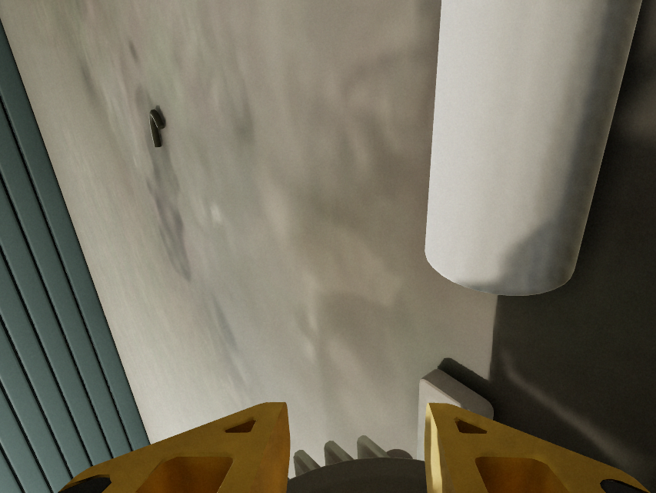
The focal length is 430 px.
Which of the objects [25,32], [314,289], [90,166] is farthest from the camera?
[25,32]

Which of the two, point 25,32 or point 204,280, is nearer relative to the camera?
point 204,280

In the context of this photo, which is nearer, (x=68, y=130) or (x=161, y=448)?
(x=161, y=448)

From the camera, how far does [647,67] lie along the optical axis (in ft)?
0.337

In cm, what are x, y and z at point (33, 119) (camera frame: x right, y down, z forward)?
(-104.7, -45.4, 161.5)

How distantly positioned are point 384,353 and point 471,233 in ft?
0.472

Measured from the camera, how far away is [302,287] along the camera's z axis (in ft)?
0.966

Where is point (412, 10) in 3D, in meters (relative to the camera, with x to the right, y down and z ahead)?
(0.030, -0.084, 0.154)

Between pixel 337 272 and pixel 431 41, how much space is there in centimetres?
13.5

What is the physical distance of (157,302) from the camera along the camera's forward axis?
30.29 inches

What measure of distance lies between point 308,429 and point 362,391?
122mm

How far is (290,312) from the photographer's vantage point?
1.061ft

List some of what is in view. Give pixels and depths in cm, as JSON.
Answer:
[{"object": "white cylinder", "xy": [526, 142], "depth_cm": 9.3}]

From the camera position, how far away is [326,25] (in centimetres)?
19.5

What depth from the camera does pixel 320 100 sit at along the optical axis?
0.706ft

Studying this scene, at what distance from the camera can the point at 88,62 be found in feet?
2.030

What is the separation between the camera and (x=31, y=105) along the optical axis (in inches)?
62.65

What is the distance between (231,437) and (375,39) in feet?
0.511
